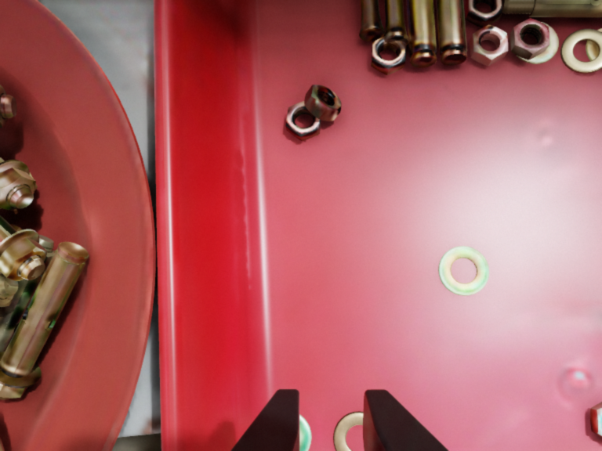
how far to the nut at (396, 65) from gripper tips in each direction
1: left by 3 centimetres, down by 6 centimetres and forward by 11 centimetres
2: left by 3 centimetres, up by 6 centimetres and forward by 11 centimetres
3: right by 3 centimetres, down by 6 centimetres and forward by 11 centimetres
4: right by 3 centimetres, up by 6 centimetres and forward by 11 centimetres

4

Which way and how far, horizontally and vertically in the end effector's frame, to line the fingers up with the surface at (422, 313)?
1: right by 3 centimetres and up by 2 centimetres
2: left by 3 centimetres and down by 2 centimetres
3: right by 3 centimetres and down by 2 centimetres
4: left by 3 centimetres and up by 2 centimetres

3

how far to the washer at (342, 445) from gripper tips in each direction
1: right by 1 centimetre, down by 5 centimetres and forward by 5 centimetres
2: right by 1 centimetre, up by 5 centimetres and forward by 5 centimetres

1

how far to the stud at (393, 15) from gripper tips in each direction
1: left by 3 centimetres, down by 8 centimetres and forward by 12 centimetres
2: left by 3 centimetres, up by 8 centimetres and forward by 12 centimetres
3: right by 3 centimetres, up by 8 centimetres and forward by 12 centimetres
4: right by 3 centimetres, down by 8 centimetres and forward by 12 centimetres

3

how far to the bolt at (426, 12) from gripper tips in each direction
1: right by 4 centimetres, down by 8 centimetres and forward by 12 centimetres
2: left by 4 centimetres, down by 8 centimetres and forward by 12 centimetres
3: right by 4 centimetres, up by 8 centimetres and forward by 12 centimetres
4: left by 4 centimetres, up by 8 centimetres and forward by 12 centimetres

3

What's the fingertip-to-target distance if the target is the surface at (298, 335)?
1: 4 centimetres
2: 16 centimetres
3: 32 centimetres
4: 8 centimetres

4

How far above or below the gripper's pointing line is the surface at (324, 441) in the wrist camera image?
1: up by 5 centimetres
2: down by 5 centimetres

2

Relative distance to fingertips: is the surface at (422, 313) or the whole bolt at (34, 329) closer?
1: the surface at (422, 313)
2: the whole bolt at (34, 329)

1

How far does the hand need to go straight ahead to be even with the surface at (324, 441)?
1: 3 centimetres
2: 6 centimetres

2

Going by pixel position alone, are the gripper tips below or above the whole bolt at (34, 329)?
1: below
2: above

1

